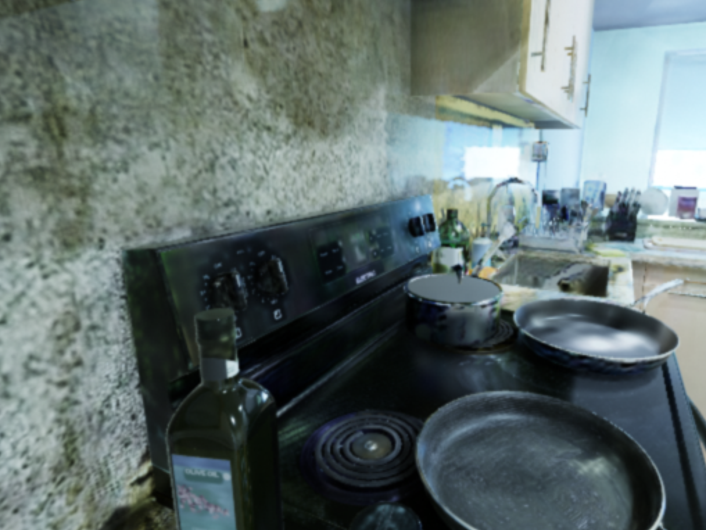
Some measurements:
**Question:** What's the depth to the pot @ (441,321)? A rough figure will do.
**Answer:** I'd estimate 34 in.

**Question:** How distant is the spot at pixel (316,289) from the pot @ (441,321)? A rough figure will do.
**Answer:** Looks like 11 in.

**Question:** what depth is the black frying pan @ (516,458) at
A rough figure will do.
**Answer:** About 21 in from the camera.

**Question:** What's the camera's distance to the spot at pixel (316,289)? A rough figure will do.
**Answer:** Roughly 28 in from the viewpoint.

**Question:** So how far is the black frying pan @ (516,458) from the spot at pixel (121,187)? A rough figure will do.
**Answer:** 23 in

